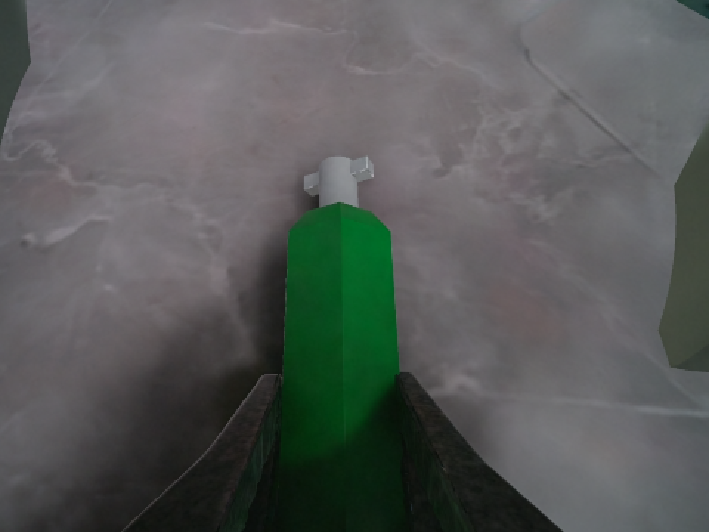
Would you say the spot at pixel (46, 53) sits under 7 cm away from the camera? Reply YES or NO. NO
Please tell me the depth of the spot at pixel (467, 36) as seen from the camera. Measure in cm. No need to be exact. 18 cm
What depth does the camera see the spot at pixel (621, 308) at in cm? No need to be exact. 14 cm
